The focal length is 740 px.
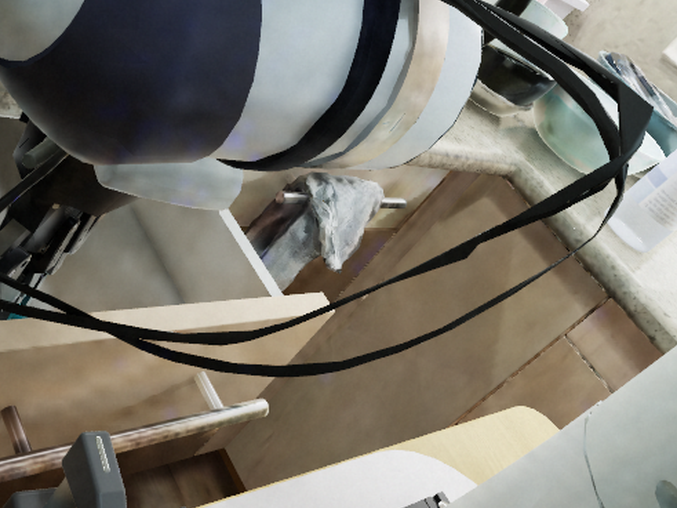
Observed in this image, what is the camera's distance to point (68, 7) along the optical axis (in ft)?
0.55

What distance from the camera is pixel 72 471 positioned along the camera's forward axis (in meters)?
0.32

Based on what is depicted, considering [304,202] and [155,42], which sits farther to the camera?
[304,202]

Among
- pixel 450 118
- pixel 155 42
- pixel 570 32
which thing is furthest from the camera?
pixel 570 32

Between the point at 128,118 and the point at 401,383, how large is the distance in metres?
0.94

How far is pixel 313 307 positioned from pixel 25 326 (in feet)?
0.69

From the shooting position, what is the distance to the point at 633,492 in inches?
7.98

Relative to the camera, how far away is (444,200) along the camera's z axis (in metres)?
1.00

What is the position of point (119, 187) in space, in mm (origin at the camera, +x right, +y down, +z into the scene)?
(-88, -27, 291)

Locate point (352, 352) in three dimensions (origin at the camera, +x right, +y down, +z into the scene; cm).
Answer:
(2.0, 15.0, 113.7)

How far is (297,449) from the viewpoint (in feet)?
3.98

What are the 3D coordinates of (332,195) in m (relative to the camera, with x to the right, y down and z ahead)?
(-0.006, -0.057, 0.723)

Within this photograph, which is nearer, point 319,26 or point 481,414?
point 319,26

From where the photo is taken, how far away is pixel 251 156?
0.784ft

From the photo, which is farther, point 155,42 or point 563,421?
point 563,421

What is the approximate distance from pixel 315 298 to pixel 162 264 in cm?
14.9

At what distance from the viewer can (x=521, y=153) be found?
95.2cm

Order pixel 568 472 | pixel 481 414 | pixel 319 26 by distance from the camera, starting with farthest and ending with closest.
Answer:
pixel 481 414, pixel 568 472, pixel 319 26

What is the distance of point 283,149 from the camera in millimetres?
236

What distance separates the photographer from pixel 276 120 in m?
0.22

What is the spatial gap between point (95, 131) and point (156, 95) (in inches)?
0.92

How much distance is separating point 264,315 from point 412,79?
0.839ft

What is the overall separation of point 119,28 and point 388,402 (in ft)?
3.20
